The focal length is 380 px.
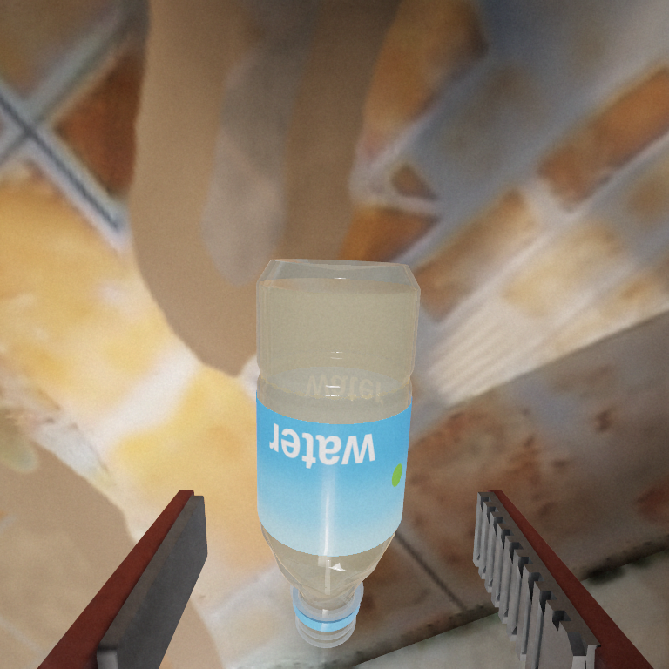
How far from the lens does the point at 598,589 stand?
0.627 ft

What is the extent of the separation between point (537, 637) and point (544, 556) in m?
0.014

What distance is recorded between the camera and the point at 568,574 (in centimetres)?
7.2

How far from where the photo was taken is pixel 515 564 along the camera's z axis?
3.05 inches

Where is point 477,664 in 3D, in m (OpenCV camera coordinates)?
(0.069, 0.160, 0.185)

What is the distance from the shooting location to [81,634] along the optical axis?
60 mm

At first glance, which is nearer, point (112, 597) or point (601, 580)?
point (112, 597)

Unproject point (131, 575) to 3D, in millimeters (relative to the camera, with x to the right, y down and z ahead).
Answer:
(-38, 45, 72)

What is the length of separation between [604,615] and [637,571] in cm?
18.0

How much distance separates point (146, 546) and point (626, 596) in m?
0.222

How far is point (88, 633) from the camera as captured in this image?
60 mm

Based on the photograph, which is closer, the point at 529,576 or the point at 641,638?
the point at 529,576

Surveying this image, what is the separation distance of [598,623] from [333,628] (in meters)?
0.123

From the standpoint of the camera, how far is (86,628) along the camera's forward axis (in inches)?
2.41

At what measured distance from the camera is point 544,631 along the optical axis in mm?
66

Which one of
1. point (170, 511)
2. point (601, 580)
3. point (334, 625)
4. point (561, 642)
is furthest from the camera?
point (601, 580)

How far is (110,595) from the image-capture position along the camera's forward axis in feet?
0.221

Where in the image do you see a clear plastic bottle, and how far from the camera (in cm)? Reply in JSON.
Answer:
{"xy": [326, 544], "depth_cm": 12.7}
